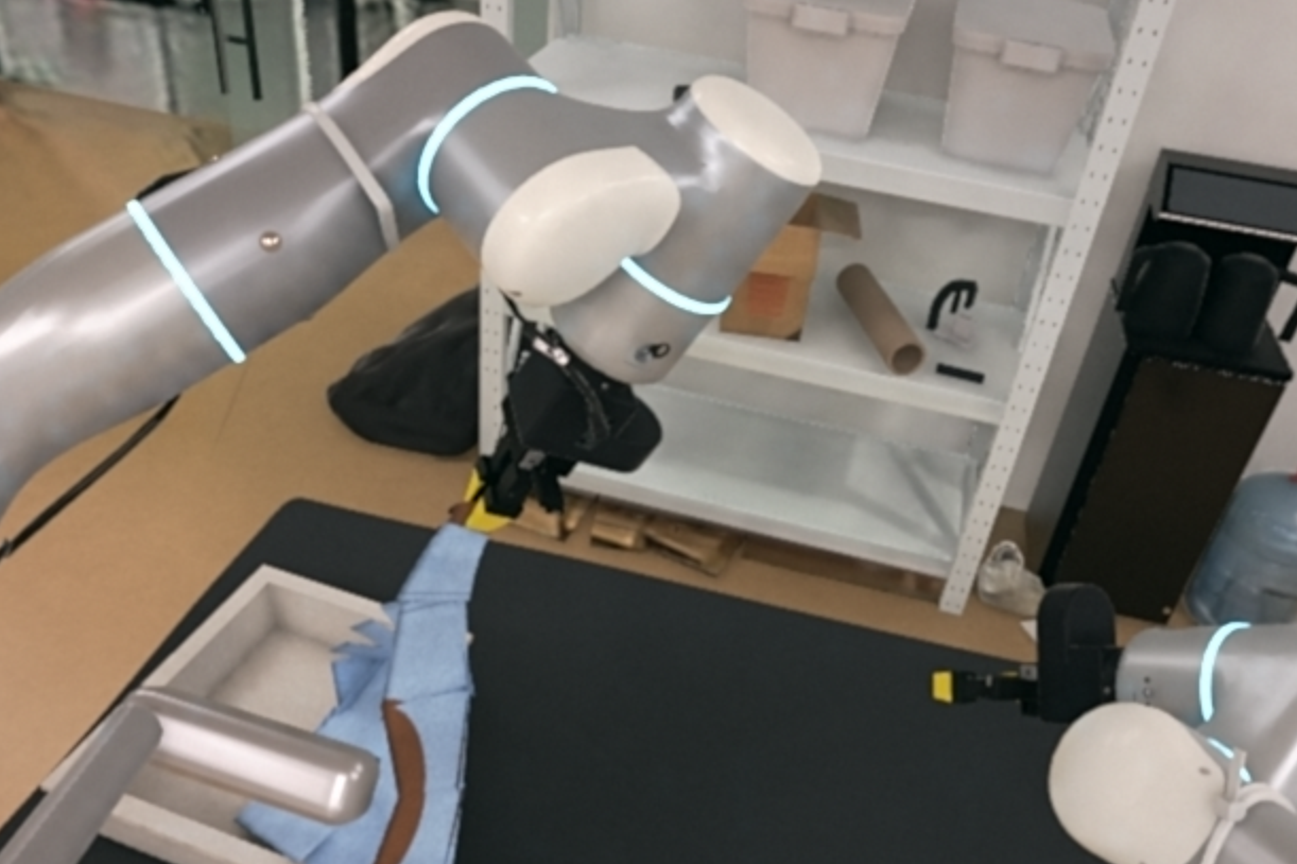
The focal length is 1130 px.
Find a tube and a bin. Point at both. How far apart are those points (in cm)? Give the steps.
Tube: at (875, 319), depth ≈ 242.1 cm
Bin: at (1036, 88), depth ≈ 205.4 cm
Offset across the image ≈ 43.1 cm
Depth offset = 242.1 − 205.4 = 36.7 cm
Total distance = √(offset across the image² + depth offset²) = √(43.1² + 36.7²) = 56.6 cm
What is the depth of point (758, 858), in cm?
118.5
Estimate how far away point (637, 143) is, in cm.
65.8
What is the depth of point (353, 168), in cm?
62.8
